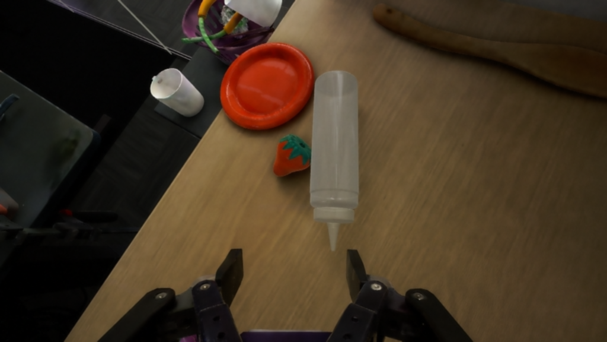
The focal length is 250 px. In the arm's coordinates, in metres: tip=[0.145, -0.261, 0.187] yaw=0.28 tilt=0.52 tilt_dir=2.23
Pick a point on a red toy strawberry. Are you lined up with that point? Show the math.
Red toy strawberry: at (287, 162)
Spot straight below the gripper: (317, 252)
Error right in the image ≈ -0.024 m
Error up in the image ≈ 0.093 m
Image right, in the arm's axes = (cos(yaw), sin(yaw)) = (cos(0.28), sin(0.28)) = (0.961, 0.276)
Image up, in the arm's axes = (-sin(yaw), cos(yaw)) = (-0.276, 0.961)
Move = error right × image right + error up × image up = -0.024 × (0.961, 0.276) + 0.093 × (-0.276, 0.961) = (-0.049, 0.083) m
Target = tip + move = (0.145, -0.261) + (-0.049, 0.083) = (0.096, -0.178) m
Length of the move = √((-0.049)² + 0.083²) = 0.096 m
Lined up (within 0.02 m)? 0.096 ≥ 0.02, so no
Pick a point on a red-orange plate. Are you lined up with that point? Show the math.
Red-orange plate: at (261, 94)
Spot straight below the gripper: (317, 252)
Error right in the image ≈ -0.073 m
Error up in the image ≈ 0.207 m
Image right, in the arm's axes = (cos(yaw), sin(yaw)) = (cos(0.28), sin(0.28)) = (0.961, 0.276)
Image up, in the arm's axes = (-sin(yaw), cos(yaw)) = (-0.276, 0.961)
Move = error right × image right + error up × image up = -0.073 × (0.961, 0.276) + 0.207 × (-0.276, 0.961) = (-0.127, 0.179) m
Target = tip + move = (0.145, -0.261) + (-0.127, 0.179) = (0.018, -0.082) m
Length of the move = √((-0.127)² + 0.179²) = 0.219 m
Lined up (within 0.02 m)? 0.219 ≥ 0.02, so no
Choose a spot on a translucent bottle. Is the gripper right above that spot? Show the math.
Translucent bottle: at (329, 133)
Spot straight below the gripper: (317, 252)
Error right in the image ≈ 0.024 m
Error up in the image ≈ 0.116 m
Image right, in the arm's axes = (cos(yaw), sin(yaw)) = (cos(0.28), sin(0.28)) = (0.961, 0.276)
Image up, in the arm's axes = (-sin(yaw), cos(yaw)) = (-0.276, 0.961)
Move = error right × image right + error up × image up = 0.024 × (0.961, 0.276) + 0.116 × (-0.276, 0.961) = (-0.009, 0.118) m
Target = tip + move = (0.145, -0.261) + (-0.009, 0.118) = (0.136, -0.143) m
Length of the move = √((-0.009)² + 0.118²) = 0.118 m
Lined up (within 0.02 m)? 0.118 ≥ 0.02, so no
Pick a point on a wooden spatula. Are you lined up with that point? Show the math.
Wooden spatula: at (562, 64)
Spot straight below the gripper: (317, 252)
Error right in the image ≈ 0.266 m
Error up in the image ≈ 0.188 m
Image right, in the arm's axes = (cos(yaw), sin(yaw)) = (cos(0.28), sin(0.28)) = (0.961, 0.276)
Image up, in the arm's axes = (-sin(yaw), cos(yaw)) = (-0.276, 0.961)
Move = error right × image right + error up × image up = 0.266 × (0.961, 0.276) + 0.188 × (-0.276, 0.961) = (0.204, 0.254) m
Target = tip + move = (0.145, -0.261) + (0.204, 0.254) = (0.349, -0.007) m
Length of the move = √(0.204² + 0.254²) = 0.326 m
Lined up (within 0.02 m)? 0.326 ≥ 0.02, so no
